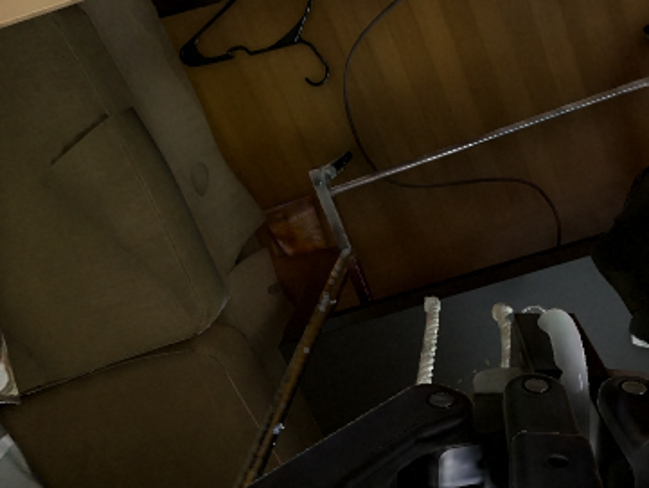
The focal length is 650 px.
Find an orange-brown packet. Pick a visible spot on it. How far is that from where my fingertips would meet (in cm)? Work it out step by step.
Where the fingertips would meet: pixel (542, 348), depth ≈ 16.9 cm
Orange-brown packet: pixel (297, 233), depth ≈ 143.4 cm
Ahead = object depth - fingertip depth = 143.4 - 16.9 = 126.5 cm
Right of the fingertips ≈ -27.3 cm
Down from the fingertips ≈ -12.0 cm
Total distance = √(ahead² + right² + down²) = √(126.5² + (-27.3)² + (-12.0)²) = 130.0 cm
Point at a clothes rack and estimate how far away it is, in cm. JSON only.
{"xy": [317, 321], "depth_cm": 103.5}
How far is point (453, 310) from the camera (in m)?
1.006
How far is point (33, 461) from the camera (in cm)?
121.2
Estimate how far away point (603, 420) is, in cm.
12.3
